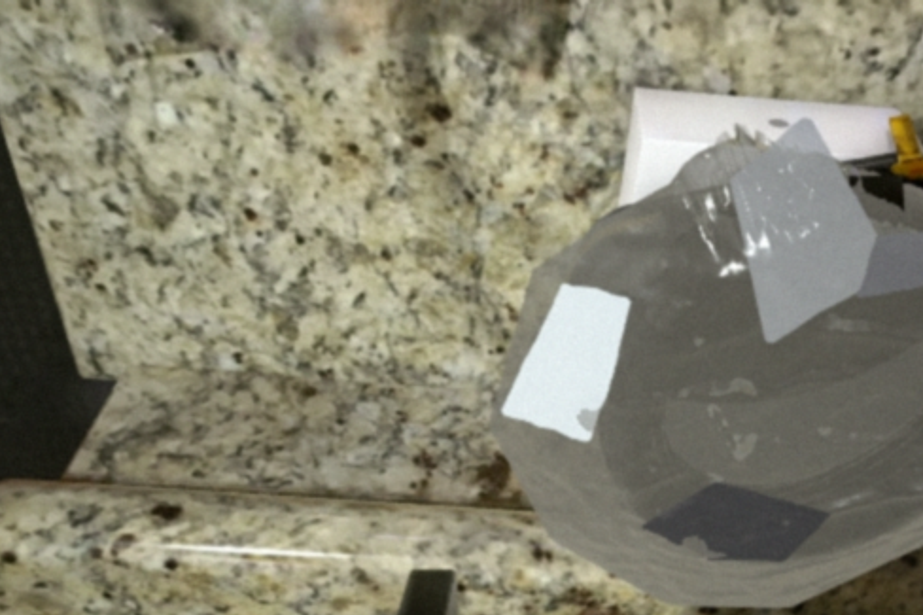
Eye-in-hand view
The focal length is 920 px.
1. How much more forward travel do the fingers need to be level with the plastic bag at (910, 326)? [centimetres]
8.9cm
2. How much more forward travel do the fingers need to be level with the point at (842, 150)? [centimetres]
16.6cm
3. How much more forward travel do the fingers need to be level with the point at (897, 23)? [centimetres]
19.2cm
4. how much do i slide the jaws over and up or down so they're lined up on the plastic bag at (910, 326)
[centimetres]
Right: 7.0cm, then up: 3.4cm
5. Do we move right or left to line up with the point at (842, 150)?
Right
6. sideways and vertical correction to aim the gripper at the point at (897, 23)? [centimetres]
Right: 9.6cm, then up: 12.4cm
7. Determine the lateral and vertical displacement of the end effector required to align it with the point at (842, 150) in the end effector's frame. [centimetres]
Right: 7.2cm, then up: 8.1cm
